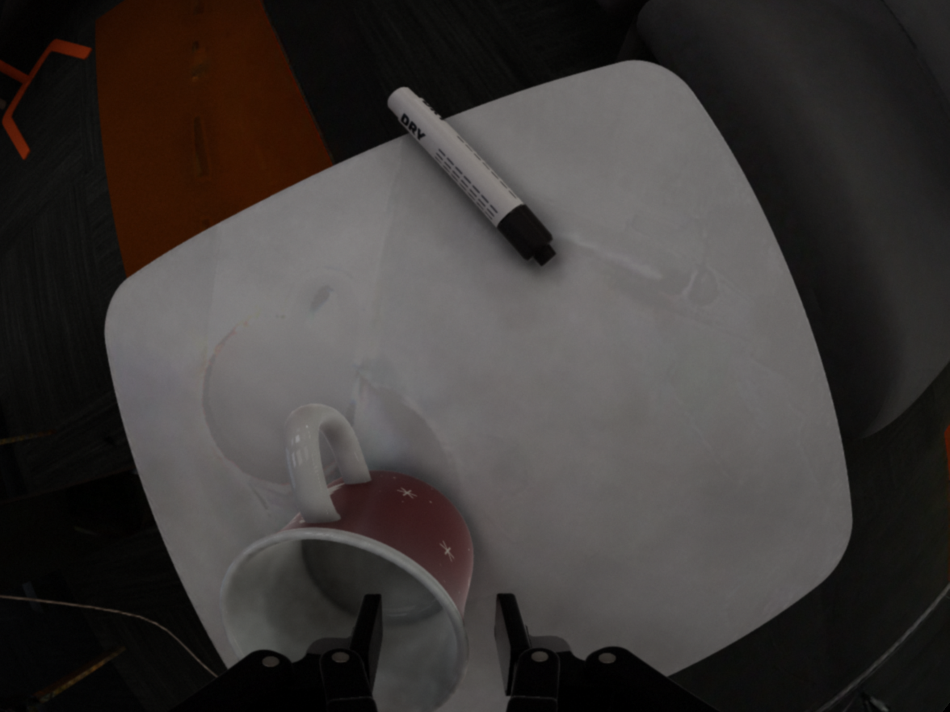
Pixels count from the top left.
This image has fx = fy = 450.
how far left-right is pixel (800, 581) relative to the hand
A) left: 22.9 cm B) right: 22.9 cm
B) right: 22.9 cm
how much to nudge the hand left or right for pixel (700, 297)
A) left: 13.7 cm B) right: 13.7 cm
B) right: 13.7 cm
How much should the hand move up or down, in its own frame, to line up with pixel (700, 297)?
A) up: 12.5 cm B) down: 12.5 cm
A) up: 12.5 cm
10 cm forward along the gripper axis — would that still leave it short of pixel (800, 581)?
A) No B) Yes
A) No
